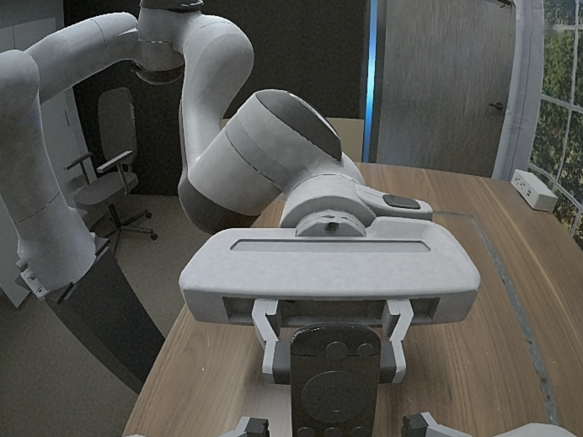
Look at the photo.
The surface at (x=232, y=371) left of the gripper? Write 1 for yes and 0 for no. 1
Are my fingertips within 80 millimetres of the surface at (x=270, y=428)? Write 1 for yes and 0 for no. 0
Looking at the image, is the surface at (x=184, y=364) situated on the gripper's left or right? left
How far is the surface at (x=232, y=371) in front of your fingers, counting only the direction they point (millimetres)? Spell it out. one hundred thirty-six millimetres
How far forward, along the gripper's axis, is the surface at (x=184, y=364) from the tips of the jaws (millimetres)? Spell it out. one hundred thirty-seven millimetres
